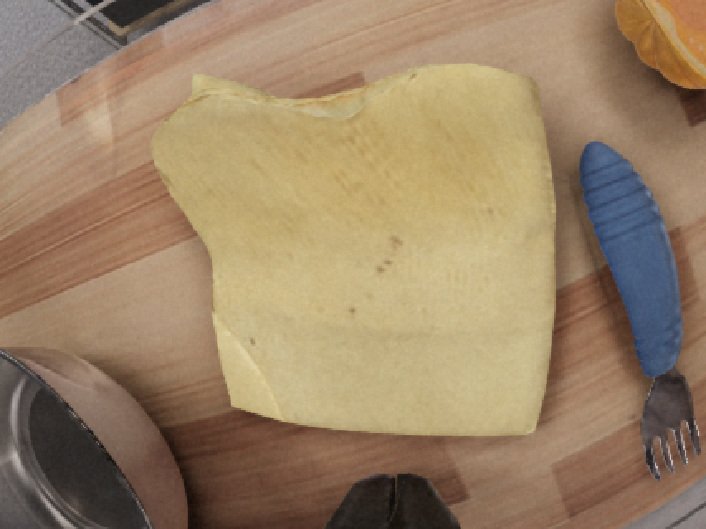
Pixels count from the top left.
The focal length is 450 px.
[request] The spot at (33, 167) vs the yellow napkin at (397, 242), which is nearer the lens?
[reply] the yellow napkin at (397, 242)
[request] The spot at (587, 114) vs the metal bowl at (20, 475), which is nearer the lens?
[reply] the spot at (587, 114)
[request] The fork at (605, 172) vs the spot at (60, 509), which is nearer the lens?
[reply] the fork at (605, 172)
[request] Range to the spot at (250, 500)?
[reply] 15.0 centimeters
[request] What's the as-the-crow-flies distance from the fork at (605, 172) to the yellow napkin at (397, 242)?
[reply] 6.8 centimeters
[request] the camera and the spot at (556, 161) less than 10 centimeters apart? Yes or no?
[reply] no
